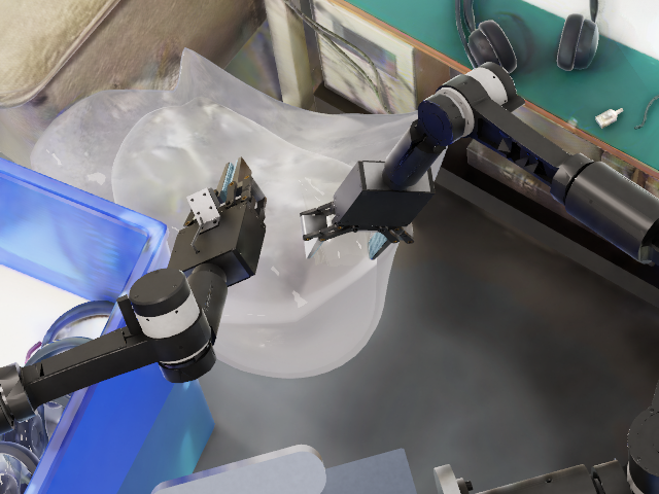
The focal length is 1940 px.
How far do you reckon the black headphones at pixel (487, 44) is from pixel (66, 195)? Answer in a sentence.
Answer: Measured in 3D, the distance from the black headphones at pixel (487, 44) to pixel (66, 195) is 0.55 m.
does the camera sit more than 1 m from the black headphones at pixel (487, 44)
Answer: Yes.
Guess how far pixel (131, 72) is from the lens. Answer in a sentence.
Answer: The estimated depth of pixel (131, 72) from the camera is 2.92 m.
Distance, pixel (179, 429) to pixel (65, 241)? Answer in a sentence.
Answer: A straight line from pixel (179, 429) to pixel (65, 241) would be 0.42 m long.
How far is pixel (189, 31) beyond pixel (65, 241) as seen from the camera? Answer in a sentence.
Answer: From the camera, pixel (189, 31) is more distant than pixel (65, 241) by 0.46 m.
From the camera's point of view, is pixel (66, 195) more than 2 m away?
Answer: Yes.
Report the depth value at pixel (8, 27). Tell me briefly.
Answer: The photo places pixel (8, 27) at a depth of 2.65 m.
